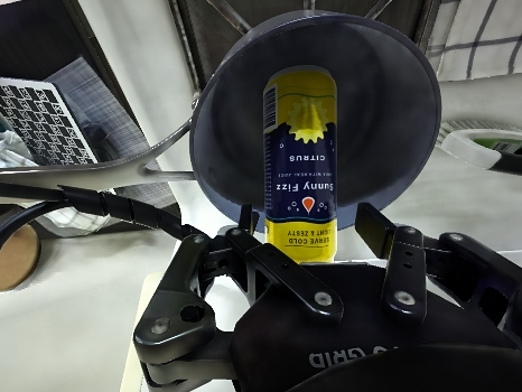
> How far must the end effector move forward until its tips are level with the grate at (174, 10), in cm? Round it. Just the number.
9
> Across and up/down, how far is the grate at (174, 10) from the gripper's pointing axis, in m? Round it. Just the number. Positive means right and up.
-0.11, 0.15
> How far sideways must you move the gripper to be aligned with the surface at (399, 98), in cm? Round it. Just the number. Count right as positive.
8
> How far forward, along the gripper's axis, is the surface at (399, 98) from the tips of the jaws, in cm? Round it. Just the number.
4
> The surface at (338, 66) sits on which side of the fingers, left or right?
right
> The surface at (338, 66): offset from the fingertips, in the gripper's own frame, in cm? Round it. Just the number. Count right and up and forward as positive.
3, 10, 6
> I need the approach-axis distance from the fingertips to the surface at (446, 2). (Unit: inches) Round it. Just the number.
3
